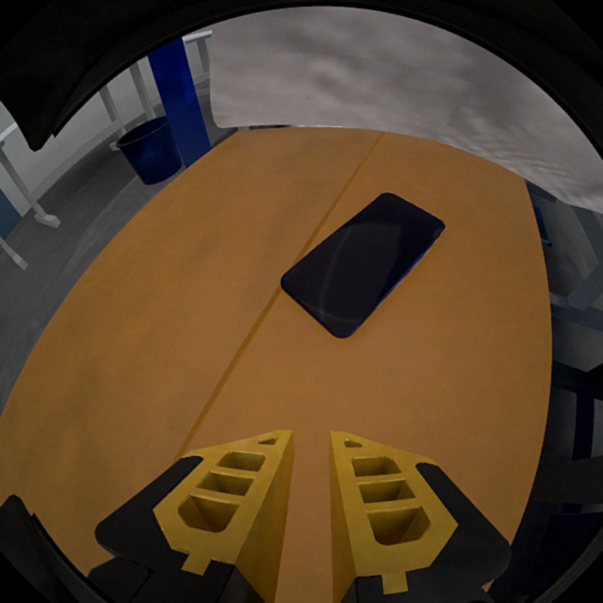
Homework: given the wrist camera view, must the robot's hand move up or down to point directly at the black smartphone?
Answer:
Up.
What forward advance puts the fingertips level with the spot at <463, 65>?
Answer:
11.6 cm.
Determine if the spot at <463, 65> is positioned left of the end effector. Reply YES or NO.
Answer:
NO.
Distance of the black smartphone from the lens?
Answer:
22.0 cm.
